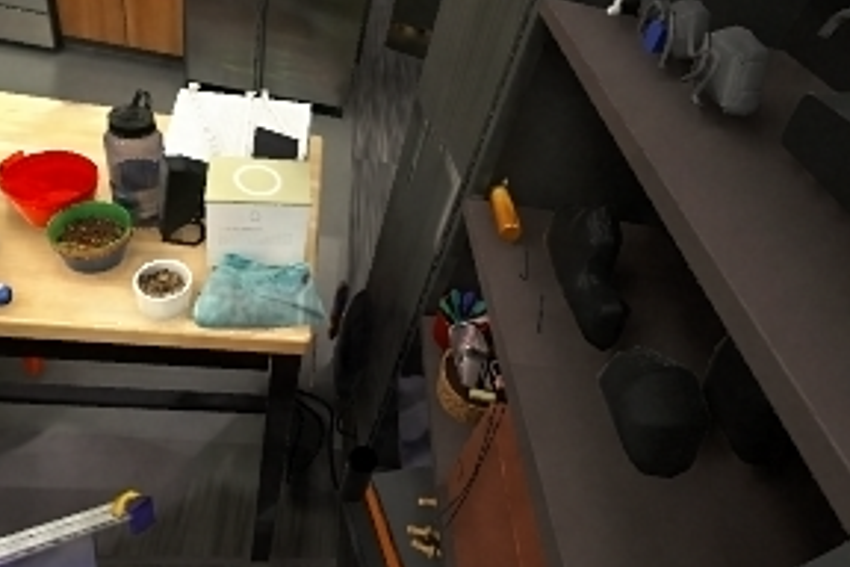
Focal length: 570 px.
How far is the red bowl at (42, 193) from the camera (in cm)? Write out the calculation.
True size ≈ 14.8 cm
Opposite edges: (12, 202), (84, 156)
Size in the image = √((84 − 12)² + (202 − 156)²) = 85 px
Distance from the camera = focal length × true size ÷ size in the image = 570 × 14.8 ÷ 85 = 99.2 cm
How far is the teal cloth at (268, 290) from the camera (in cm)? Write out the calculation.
True size ≈ 18.5 cm
Opposite edges: (200, 290), (318, 290)
Size in the image = 318 − 200 = 118 px
Distance from the camera = focal length × true size ÷ size in the image = 570 × 18.5 ÷ 118 = 89.4 cm
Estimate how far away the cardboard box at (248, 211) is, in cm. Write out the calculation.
True size ≈ 16.1 cm
Opposite edges: (206, 211), (309, 211)
Size in the image = 309 − 206 = 103 px
Distance from the camera = focal length × true size ÷ size in the image = 570 × 16.1 ÷ 103 = 89.1 cm
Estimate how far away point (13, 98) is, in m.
1.20
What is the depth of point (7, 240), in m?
0.92
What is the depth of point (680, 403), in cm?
66.9
